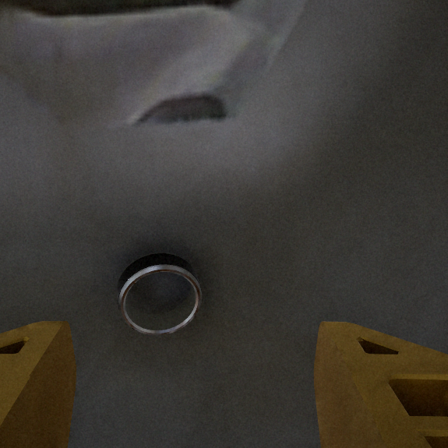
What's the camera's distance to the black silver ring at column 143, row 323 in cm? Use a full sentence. Looking through the camera, the black silver ring at column 143, row 323 is about 14.3 cm away.
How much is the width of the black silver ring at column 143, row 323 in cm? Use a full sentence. The real width of the black silver ring at column 143, row 323 is roughly 2.1 cm.
